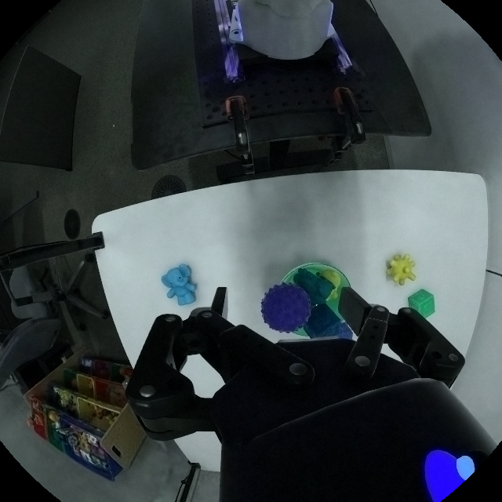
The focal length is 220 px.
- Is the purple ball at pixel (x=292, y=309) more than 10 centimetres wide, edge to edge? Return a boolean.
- False
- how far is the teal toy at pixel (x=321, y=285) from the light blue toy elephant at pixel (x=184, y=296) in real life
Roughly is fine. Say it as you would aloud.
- Thirty centimetres
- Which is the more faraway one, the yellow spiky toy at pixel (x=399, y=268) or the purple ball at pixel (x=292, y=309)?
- The yellow spiky toy
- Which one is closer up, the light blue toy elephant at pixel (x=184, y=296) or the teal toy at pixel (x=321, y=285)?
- The teal toy
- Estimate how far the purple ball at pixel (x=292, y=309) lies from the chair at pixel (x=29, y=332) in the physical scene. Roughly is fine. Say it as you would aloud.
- One hundred thirty-eight centimetres
